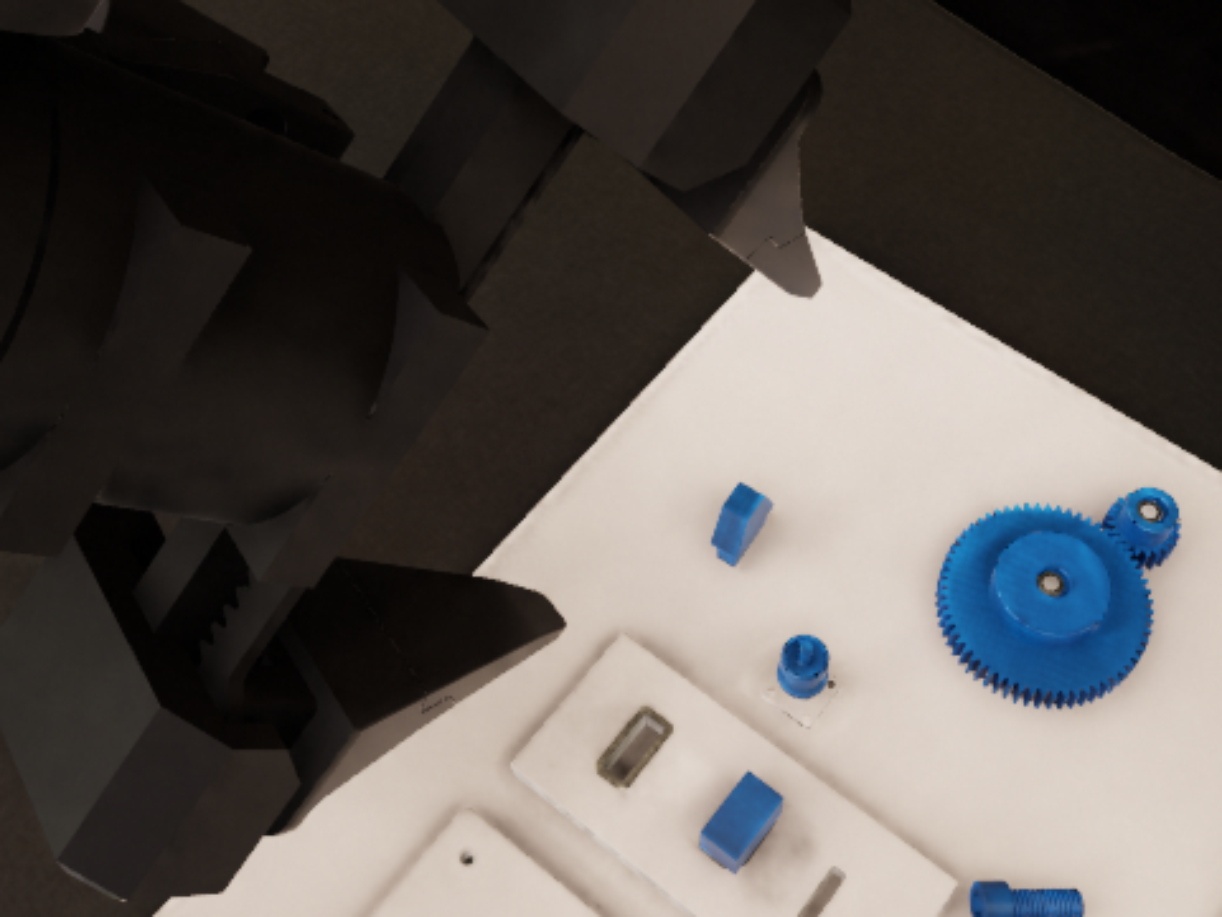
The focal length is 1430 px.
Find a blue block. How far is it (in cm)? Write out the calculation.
Location: (735, 834)
Edges: (714, 858), (768, 785)
Apparent span = sqrt((768 - 714)**2 + (858 - 785)**2) = 91 px
Real span ~ 2.4 cm
Distance from the camera = focal length * real span / apparent span = 1430 * 2.4 / 91 = 37.7 cm
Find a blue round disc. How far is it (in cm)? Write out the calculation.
Location: (1037, 643)
Edges: (955, 540), (1130, 671)
Apparent span = sqrt((1130 - 955)**2 + (671 - 540)**2) = 219 px
Real span ~ 6.2 cm
Distance from the camera = focal length * real span / apparent span = 1430 * 6.2 / 219 = 40.5 cm
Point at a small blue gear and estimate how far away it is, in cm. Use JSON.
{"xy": [1141, 534], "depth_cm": 42.6}
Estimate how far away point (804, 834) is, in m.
0.390
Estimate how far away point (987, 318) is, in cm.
49.6
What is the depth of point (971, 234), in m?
0.515
